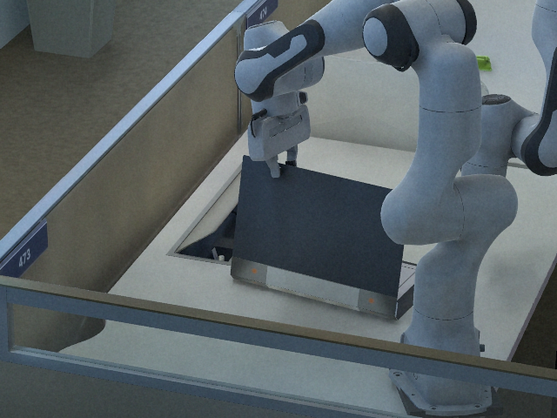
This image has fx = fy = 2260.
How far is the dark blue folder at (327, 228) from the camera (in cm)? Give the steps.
Physical size ≈ 25.4 cm
Edges: (312, 298), (340, 176)
Apparent size = sqrt((340 - 312)^2 + (298 - 176)^2) = 125 px
Depth = focal length * physical size / apparent size = 2260 * 25.4 / 125 = 459.2 cm
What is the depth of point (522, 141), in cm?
438.8
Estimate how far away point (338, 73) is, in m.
5.114
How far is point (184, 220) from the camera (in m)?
4.765
